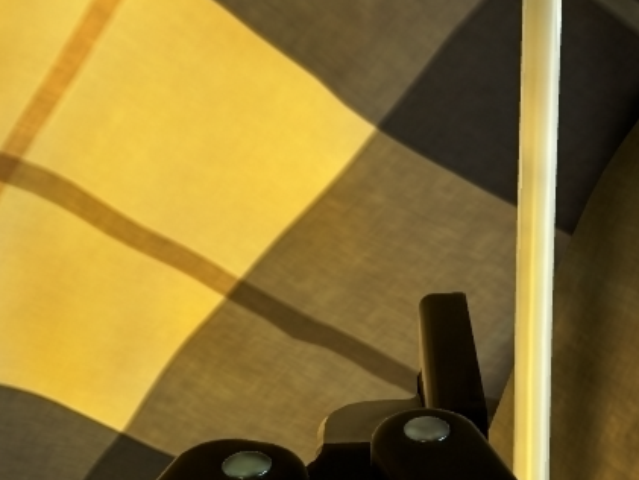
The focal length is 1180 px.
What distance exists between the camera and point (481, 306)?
35.3 centimetres

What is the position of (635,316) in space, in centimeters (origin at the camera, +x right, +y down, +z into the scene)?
(7.4, 1.8, 27.3)

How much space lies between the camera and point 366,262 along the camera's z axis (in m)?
0.343

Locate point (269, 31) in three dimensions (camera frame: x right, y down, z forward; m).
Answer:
(-0.013, -0.054, 0.304)

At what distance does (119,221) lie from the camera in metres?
0.342

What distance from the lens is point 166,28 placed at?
0.309 meters

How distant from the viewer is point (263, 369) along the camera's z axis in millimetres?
377

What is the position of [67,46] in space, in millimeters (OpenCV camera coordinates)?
(-65, -50, 310)

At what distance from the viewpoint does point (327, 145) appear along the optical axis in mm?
316

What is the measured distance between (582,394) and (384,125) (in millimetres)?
87

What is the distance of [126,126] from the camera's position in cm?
32.5

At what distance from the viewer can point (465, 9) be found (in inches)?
11.52

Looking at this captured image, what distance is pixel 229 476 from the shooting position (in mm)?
115

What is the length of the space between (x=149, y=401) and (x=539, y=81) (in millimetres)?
209

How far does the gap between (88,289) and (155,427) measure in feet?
0.196
